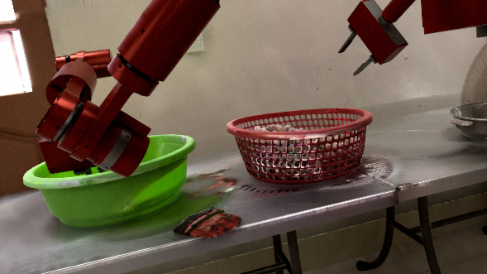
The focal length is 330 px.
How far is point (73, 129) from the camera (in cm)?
38.3
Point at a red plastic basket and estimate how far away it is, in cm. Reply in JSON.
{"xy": [277, 136], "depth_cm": 71.2}
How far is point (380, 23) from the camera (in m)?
0.857
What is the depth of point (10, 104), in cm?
112.3
